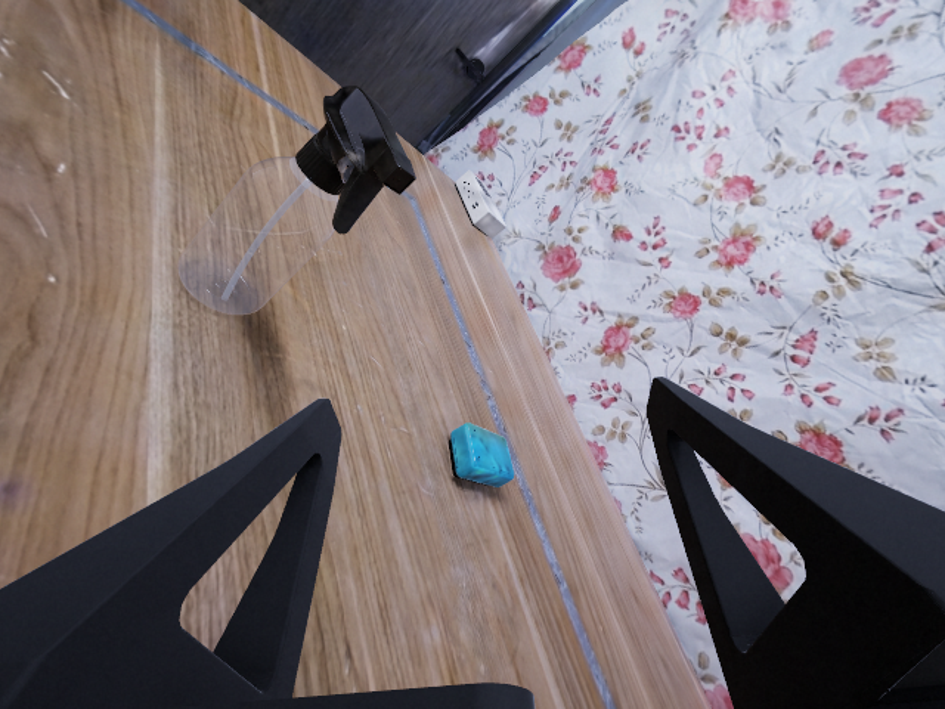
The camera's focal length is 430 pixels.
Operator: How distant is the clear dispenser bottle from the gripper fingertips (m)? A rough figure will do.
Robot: 0.22 m
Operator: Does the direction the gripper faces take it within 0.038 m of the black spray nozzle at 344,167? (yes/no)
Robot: no
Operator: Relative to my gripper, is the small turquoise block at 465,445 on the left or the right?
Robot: left
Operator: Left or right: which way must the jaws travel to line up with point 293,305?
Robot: left
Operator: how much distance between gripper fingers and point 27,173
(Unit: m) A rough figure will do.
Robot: 0.33 m
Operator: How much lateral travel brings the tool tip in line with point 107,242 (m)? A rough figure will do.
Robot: left by 0.24 m
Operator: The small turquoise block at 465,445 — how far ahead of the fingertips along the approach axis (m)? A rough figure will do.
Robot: 0.19 m
